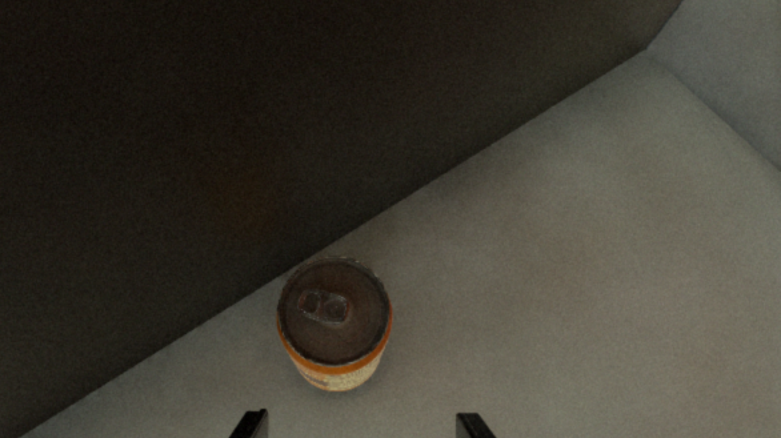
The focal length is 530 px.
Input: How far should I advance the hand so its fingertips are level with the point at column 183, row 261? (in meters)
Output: The gripper's remaining advance to be level with the point at column 183, row 261 is 0.095 meters.
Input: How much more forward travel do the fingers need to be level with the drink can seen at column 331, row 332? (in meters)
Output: Depth-wise, along the approach, the drink can seen at column 331, row 332 lies in front of the fingers by 0.082 meters.
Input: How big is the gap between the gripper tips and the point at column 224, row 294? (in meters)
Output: The straight-line distance between the gripper tips and the point at column 224, row 294 is 0.186 meters.
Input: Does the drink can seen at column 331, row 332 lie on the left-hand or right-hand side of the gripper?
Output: With the gripper as reference, the drink can seen at column 331, row 332 sits to the left.
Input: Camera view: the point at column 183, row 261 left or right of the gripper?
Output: With the gripper as reference, the point at column 183, row 261 sits to the left.
